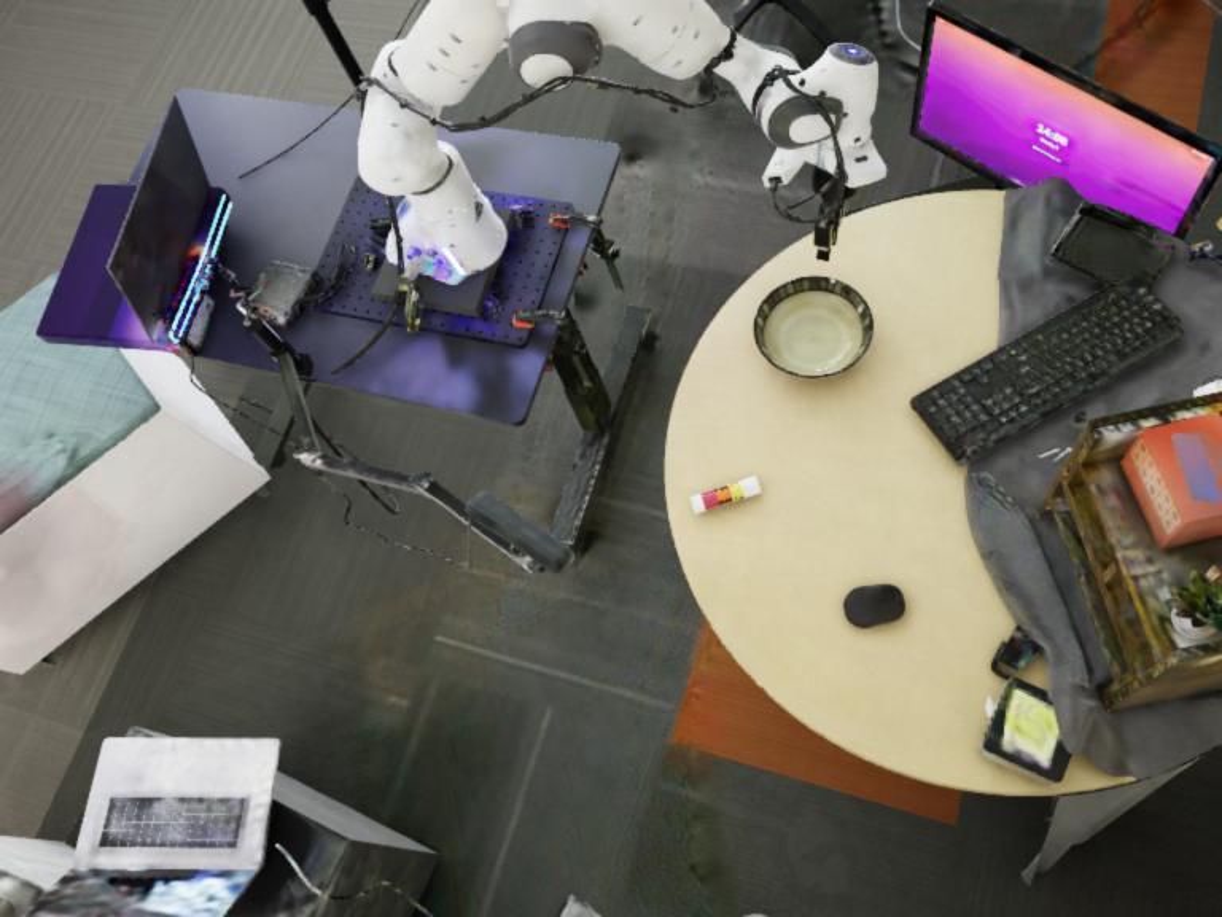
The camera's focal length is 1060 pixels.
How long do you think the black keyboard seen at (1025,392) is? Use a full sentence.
Judging from the image, the black keyboard seen at (1025,392) is about 0.44 m long.

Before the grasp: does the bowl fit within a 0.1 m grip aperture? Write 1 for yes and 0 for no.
0

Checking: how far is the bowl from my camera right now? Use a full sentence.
In camera coordinates, the bowl has a depth of 1.84 m.

